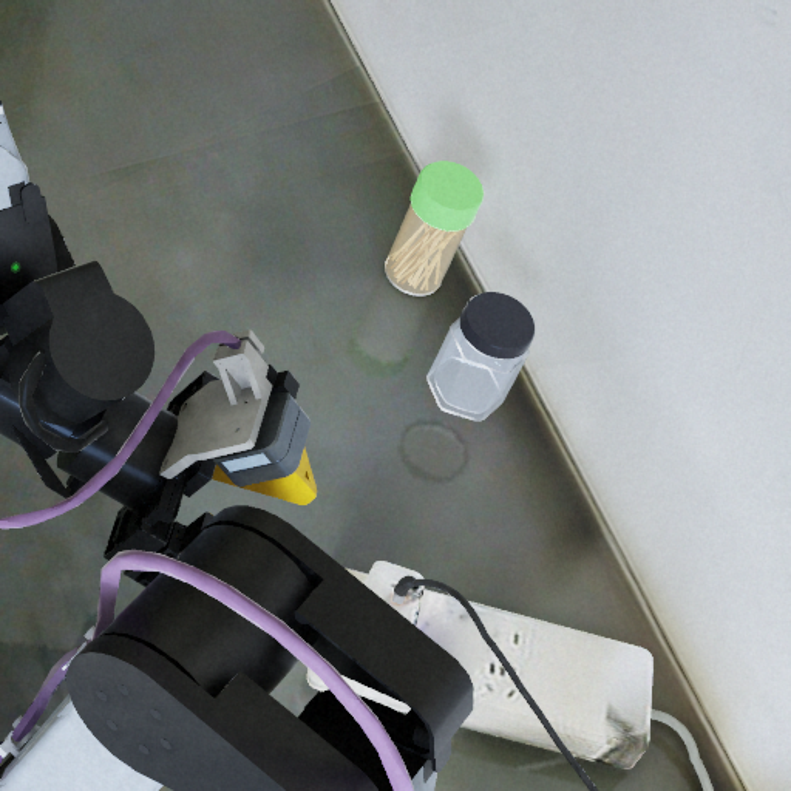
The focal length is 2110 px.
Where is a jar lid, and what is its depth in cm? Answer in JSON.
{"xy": [505, 322], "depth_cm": 137.4}
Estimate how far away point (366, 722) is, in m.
0.736
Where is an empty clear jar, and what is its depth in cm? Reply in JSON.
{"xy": [458, 382], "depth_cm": 139.0}
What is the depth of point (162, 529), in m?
1.133
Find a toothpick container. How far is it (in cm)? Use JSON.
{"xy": [427, 258], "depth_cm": 144.0}
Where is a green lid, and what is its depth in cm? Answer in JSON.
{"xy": [448, 184], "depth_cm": 141.3}
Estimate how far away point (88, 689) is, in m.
0.777
